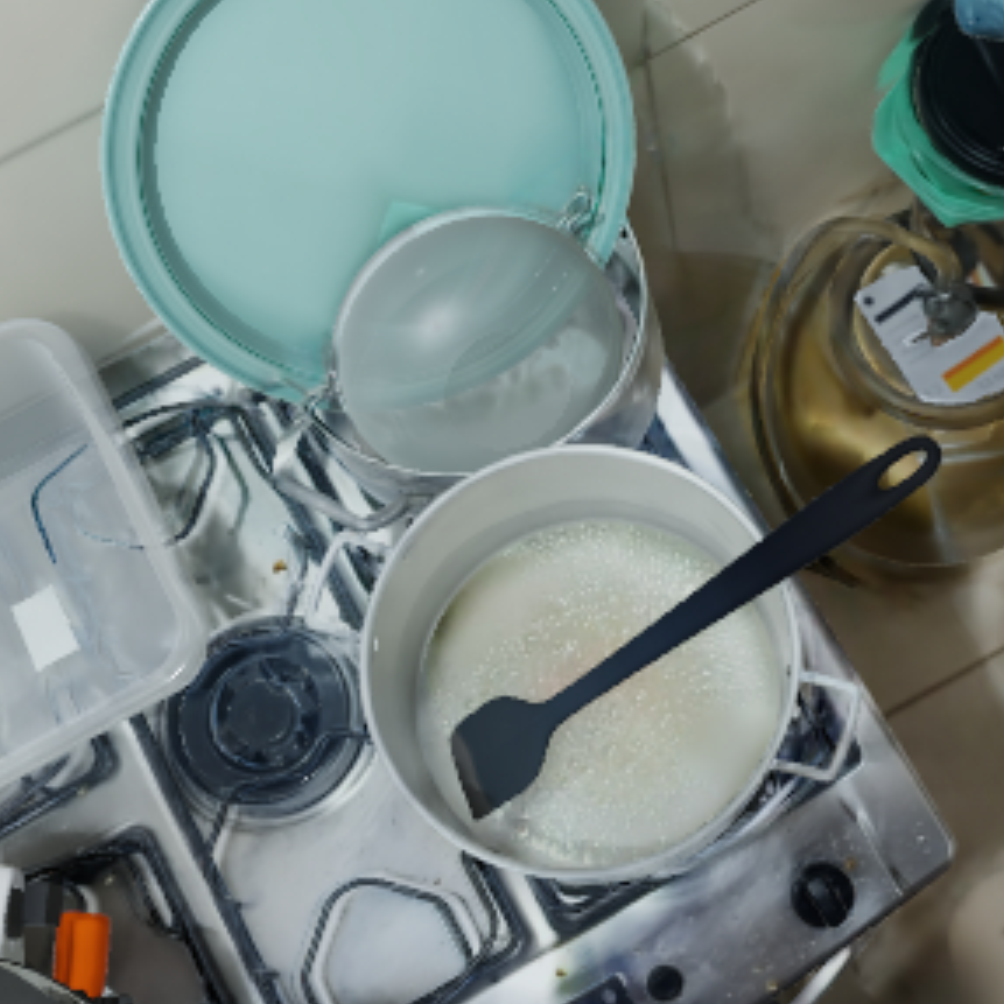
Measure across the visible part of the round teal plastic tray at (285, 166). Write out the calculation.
Physical size ≈ 34.3 cm
Edges: (112, 237), (600, 10)
Size in the image = sqrt((600 - 112)^2 + (237 - 10)^2) = 538 px
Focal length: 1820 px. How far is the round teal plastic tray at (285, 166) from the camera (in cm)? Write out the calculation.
Depth = focal length * physical size / size in the image = 1820 * 34.3 / 538 = 116.0 cm
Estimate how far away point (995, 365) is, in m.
1.91
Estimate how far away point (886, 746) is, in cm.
132.0
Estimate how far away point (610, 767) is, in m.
1.28
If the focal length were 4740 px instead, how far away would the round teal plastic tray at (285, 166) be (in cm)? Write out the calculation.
Depth = focal length * physical size / size in the image = 4740 * 34.3 / 538 = 302.2 cm
